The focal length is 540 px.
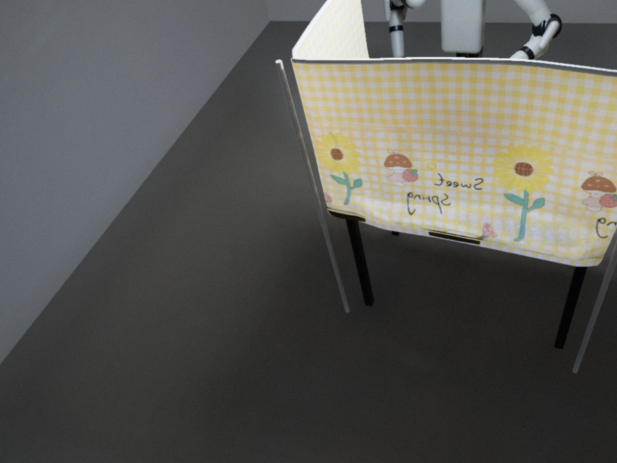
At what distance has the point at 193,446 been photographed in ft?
7.80

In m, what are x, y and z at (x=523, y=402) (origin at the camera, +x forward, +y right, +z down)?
(2.209, 0.888, 0.705)

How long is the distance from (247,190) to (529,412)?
2.05 meters

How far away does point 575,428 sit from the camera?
210.1 centimetres

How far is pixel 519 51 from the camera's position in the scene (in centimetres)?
203.2

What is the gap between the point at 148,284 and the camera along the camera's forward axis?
3.07m

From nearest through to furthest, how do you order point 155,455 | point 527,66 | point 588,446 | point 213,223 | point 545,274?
point 527,66 → point 588,446 → point 155,455 → point 545,274 → point 213,223

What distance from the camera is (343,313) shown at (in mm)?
2671

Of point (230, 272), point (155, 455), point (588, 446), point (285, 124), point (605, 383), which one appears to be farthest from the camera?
point (285, 124)

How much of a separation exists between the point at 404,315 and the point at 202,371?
3.341ft

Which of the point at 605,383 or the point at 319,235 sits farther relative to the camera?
the point at 319,235

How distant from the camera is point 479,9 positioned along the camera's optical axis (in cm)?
215.4

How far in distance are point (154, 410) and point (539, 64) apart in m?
2.17

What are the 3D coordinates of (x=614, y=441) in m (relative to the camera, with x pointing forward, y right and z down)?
(2.044, 1.170, 0.803)

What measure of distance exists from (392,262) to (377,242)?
0.537 ft

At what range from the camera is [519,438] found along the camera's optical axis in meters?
2.12

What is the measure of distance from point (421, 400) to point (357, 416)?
28.4cm

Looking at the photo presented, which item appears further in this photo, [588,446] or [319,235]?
[319,235]

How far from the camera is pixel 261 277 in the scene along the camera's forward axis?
2.93 m

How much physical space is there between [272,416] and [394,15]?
189.9 centimetres

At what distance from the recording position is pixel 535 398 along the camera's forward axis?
220.8cm

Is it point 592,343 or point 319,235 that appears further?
point 319,235

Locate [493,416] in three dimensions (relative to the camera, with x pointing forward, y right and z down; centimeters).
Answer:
(219.6, 75.7, 76.1)
